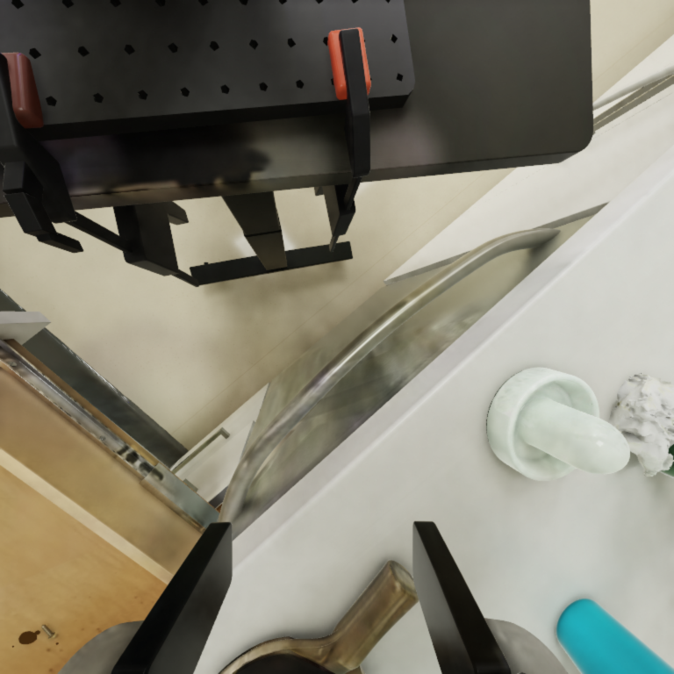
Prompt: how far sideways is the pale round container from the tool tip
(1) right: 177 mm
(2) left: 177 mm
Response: (1) right: 177 mm

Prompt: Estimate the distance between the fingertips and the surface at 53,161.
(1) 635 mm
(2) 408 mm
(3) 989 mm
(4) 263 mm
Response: (4) 263 mm

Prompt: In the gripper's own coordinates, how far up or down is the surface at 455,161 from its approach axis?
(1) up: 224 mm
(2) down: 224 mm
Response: (1) up: 224 mm

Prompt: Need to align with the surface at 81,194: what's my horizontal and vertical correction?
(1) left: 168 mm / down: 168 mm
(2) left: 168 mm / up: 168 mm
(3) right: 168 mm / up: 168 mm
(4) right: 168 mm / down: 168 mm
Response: (2) left: 168 mm / up: 168 mm

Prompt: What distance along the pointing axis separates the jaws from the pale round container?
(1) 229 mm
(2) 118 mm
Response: (2) 118 mm

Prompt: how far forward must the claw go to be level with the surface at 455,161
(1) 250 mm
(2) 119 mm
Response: (2) 119 mm

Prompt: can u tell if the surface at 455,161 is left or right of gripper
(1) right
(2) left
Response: (1) right

